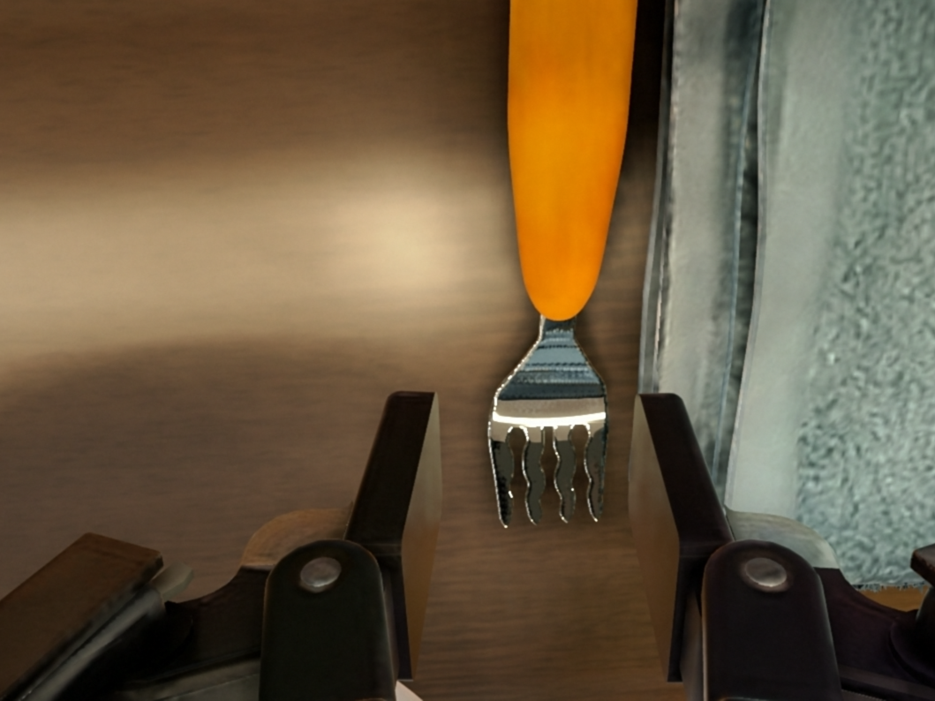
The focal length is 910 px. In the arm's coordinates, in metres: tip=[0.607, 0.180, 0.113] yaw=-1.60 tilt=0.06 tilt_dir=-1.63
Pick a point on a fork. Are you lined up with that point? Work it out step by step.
Fork: at (577, 180)
Going straight down, the gripper lands at: (514, 301)
Error right in the image ≈ 0.010 m
Error up in the image ≈ 0.030 m
Image right, in the arm's axes = (cos(yaw), sin(yaw)) = (cos(-1.60), sin(-1.60)) = (-0.029, -1.000)
Image up, in the arm's axes = (-sin(yaw), cos(yaw)) = (1.000, -0.029)
Move = error right × image right + error up × image up = 0.010 × (-0.029, -1.000) + 0.030 × (1.000, -0.029) = (0.030, -0.011) m
Goal = tip + move = (0.607, 0.180) + (0.030, -0.011) = (0.637, 0.169) m
Distance to move = √(0.030² + (-0.011)²) = 0.032 m
Lined up (within 0.02 m)? 0.032 ≥ 0.02, so no
